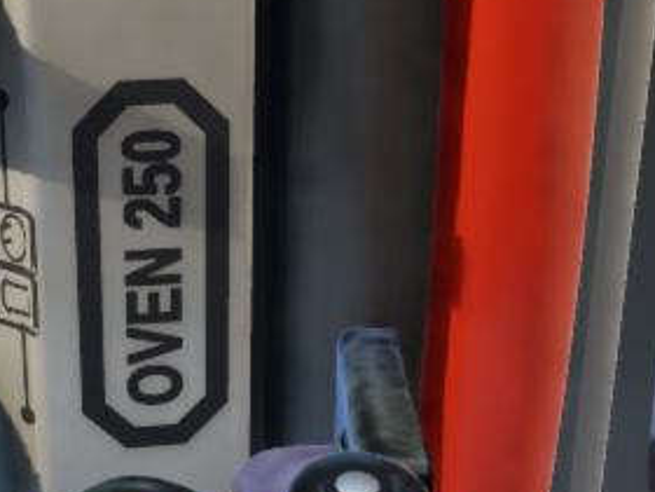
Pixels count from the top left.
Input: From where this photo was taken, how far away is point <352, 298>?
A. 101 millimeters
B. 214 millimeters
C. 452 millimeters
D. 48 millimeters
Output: B
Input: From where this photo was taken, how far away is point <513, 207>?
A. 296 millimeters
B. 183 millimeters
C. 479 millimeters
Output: B
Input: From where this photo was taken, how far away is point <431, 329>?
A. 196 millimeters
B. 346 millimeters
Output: A
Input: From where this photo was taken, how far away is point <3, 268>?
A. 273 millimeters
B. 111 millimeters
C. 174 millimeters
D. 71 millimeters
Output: C
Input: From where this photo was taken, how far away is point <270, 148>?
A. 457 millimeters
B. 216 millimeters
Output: B
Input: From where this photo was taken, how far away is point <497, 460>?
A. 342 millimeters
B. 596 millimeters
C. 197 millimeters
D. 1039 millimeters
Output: C
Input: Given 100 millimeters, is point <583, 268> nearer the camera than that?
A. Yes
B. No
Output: B
